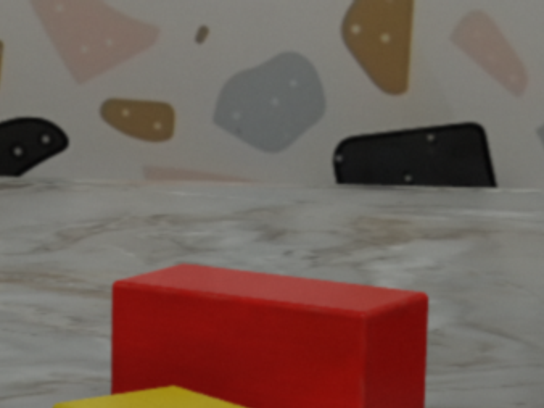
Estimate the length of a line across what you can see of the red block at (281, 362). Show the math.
Physical size ≈ 6.4 cm
Opposite edges: (111, 342), (424, 379)
Size in pixels = sqrt((424 - 111)^2 + (379 - 342)^2) = 315 px
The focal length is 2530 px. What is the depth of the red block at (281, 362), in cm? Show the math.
Distance = focal length * physical size / size in pixels = 2530 * 6.4 / 315 = 51.4 cm
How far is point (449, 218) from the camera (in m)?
0.791
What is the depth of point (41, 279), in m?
0.673
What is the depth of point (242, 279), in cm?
51.2
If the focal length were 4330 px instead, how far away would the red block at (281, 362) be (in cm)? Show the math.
Distance = focal length * physical size / size in pixels = 4330 * 6.4 / 315 = 88.0 cm
